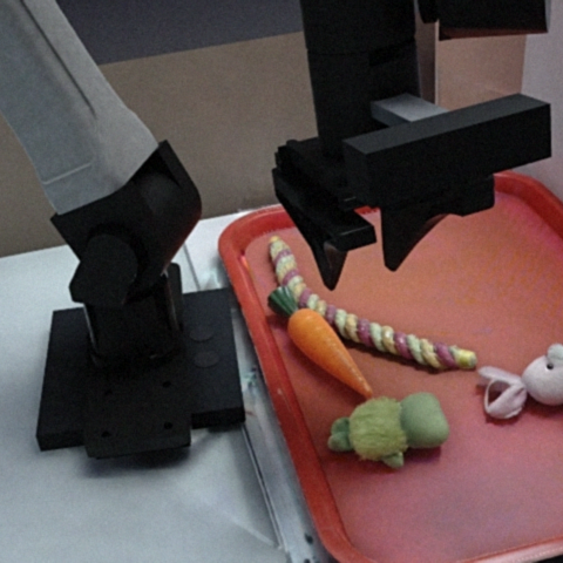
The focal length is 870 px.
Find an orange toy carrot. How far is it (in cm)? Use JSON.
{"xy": [327, 351], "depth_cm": 60.6}
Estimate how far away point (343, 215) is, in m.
0.452
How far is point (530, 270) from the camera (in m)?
0.702
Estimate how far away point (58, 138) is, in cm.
51.6
